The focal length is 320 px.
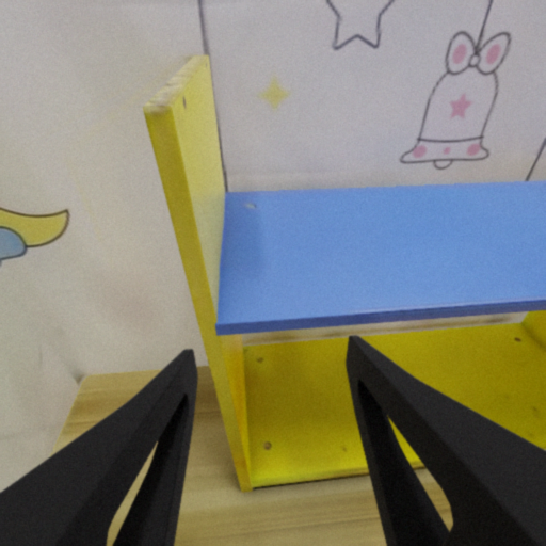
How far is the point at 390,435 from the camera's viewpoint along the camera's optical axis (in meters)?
0.094

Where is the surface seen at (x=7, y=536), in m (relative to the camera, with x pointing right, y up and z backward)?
(-0.036, -0.036, -0.044)

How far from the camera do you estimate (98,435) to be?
0.213ft

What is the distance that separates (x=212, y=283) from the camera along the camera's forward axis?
22.5cm

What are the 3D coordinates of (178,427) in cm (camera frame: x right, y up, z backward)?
(-2.9, -4.7, -9.8)

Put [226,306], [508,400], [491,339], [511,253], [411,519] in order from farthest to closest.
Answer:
[491,339]
[508,400]
[511,253]
[226,306]
[411,519]

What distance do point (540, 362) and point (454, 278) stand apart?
40.1 centimetres

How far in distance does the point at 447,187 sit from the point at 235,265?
0.952ft

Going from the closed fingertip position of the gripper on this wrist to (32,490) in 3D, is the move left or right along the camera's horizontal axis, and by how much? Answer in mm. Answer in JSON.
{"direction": "left", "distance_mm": 38}

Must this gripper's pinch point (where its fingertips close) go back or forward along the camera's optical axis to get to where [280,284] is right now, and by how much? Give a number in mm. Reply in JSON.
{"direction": "forward", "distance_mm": 145}

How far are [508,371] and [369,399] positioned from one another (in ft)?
1.769

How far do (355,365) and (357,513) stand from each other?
382 millimetres

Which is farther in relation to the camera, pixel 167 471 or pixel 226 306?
pixel 226 306

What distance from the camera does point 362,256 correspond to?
0.946 ft

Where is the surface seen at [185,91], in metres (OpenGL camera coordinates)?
(-0.049, 0.101, -0.180)

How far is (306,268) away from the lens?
0.275 m

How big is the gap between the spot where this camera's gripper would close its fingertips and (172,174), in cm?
10.7

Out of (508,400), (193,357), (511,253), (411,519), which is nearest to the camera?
(411,519)

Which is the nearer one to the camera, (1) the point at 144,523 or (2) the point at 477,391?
(1) the point at 144,523

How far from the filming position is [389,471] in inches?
3.47

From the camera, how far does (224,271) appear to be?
0.271 m

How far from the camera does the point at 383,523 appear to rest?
0.087 meters

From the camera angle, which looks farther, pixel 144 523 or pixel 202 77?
pixel 202 77

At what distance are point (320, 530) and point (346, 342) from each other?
0.260 metres

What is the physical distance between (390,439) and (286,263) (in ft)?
0.642

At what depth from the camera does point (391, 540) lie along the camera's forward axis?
0.082 m

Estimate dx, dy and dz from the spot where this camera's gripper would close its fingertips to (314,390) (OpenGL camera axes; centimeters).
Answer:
(6.1, -14.5, -36.4)
